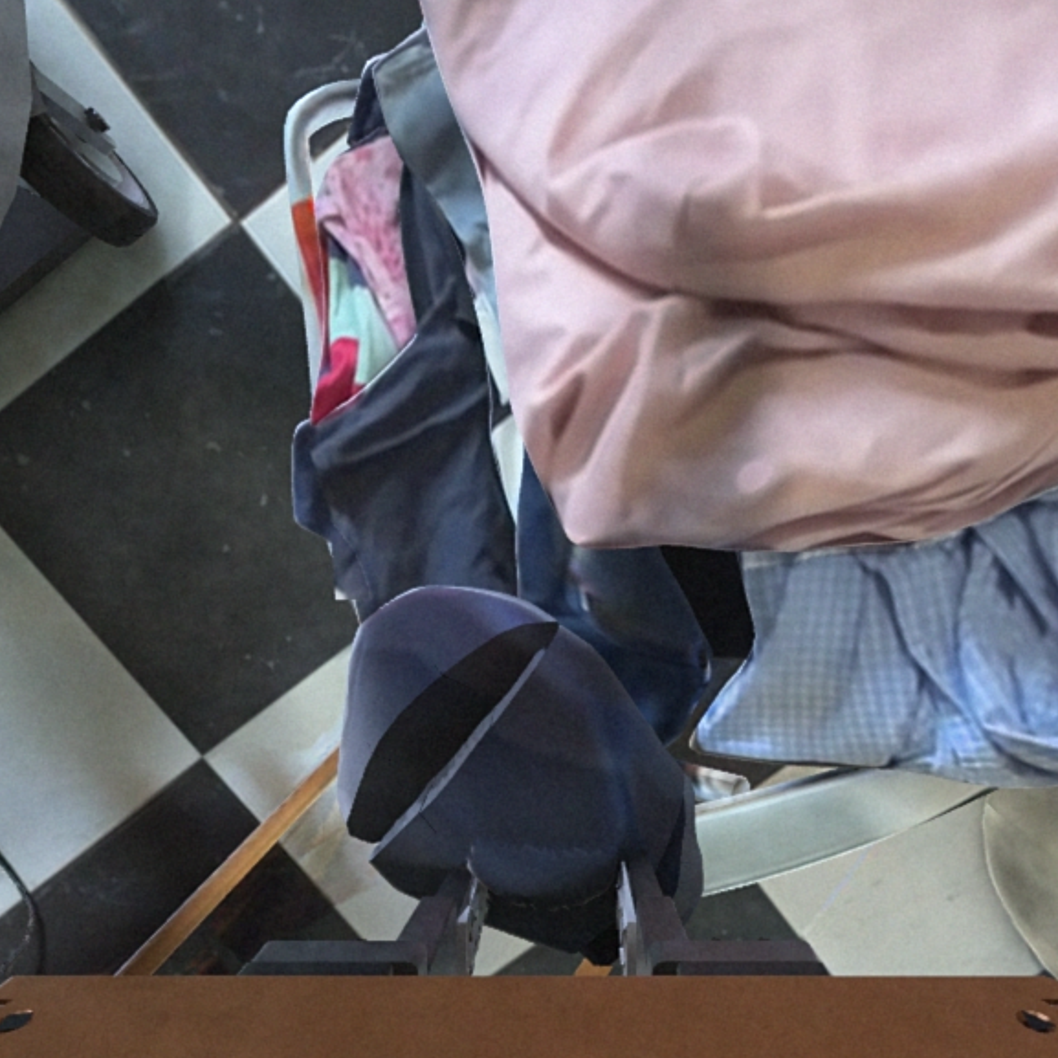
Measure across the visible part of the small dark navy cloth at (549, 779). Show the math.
Physical size ≈ 10.7 cm
Endpoints: (344, 704), (696, 833)
Size in the image = √((696 - 344)² + (833 - 704)²) = 375 px
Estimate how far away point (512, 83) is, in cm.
25.6
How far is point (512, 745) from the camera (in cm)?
17.3
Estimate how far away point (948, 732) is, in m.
0.300
